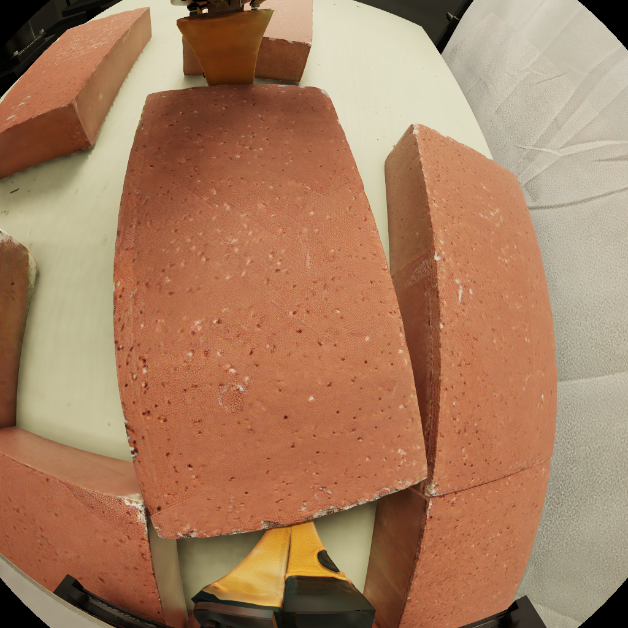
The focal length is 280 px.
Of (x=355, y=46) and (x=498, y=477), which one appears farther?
(x=355, y=46)

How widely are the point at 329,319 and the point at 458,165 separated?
0.153 meters

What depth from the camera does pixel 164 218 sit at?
4.12 inches

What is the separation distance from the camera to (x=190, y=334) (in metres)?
0.098

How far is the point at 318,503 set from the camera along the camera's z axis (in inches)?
3.68

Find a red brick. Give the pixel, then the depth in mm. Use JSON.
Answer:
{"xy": [76, 98], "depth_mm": 106}

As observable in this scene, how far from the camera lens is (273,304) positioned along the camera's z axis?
0.354ft

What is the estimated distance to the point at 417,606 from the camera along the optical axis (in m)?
0.087

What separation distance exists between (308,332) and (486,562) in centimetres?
18.3

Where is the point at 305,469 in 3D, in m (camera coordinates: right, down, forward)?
(-0.003, 0.059, 0.096)

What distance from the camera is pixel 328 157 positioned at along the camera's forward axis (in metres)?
0.133

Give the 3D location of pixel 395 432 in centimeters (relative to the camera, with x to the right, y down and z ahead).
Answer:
(3.4, 5.0, 10.8)

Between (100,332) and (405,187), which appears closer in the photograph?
(100,332)

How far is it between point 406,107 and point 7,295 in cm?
39.3

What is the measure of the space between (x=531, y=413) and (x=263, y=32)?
27.8 centimetres

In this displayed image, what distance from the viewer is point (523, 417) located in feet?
0.422

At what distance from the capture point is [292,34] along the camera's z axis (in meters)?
0.169

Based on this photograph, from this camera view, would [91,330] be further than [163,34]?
No
